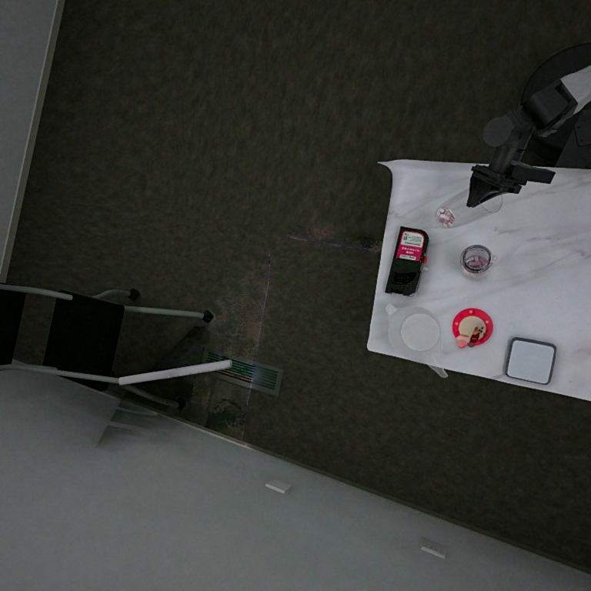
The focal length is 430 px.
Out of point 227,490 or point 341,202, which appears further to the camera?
point 341,202

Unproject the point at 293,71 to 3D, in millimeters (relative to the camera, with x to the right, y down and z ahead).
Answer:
(-11, -1248, 2423)

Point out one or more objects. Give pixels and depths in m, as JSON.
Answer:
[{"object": "clear cup", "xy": [455, 215], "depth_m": 1.108}, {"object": "clear plastic measuring jug", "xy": [419, 330], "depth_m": 1.361}, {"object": "smoky clear bottle", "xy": [480, 249], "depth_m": 1.221}, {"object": "red patterned coaster", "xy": [469, 332], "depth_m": 1.303}, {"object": "black case", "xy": [400, 271], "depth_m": 1.363}]

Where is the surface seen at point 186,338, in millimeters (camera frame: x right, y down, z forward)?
(-639, 250, 2545)

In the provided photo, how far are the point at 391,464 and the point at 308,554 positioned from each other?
0.733 metres

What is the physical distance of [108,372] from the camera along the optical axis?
2184mm

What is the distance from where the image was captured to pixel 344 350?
2183 millimetres

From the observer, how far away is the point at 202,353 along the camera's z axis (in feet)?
8.173

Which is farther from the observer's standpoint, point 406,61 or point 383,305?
point 406,61

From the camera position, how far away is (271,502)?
175.4cm

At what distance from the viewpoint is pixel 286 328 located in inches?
91.00

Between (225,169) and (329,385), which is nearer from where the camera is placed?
(329,385)

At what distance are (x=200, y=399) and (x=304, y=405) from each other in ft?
2.080

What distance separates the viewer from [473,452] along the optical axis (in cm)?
192.5

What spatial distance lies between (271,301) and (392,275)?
1084mm

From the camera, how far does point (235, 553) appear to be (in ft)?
4.493

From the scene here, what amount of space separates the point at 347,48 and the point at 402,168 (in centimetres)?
126.5

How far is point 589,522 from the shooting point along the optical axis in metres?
1.746
